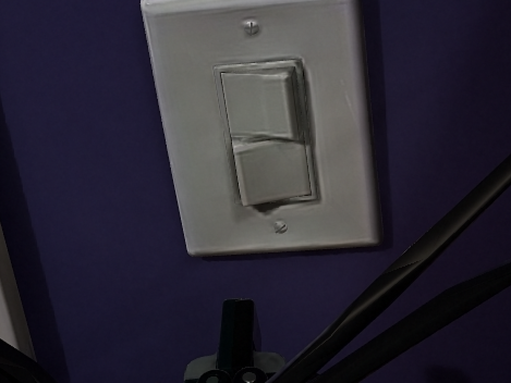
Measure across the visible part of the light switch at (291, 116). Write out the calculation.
Real size ≈ 8.0 cm
Endpoints: (163, 128), (371, 109)
Apparent size = √((371 − 163)² + (128 − 109)²) = 209 px
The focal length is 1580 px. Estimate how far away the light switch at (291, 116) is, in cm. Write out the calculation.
Depth = focal length × real size ÷ apparent size = 1580 × 8.0 ÷ 209 = 60.5 cm
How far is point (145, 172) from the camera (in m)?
0.63
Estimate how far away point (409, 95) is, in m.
0.60
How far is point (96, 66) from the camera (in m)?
0.60
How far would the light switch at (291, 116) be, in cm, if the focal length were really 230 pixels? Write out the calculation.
Depth = focal length × real size ÷ apparent size = 230 × 8.0 ÷ 209 = 8.8 cm
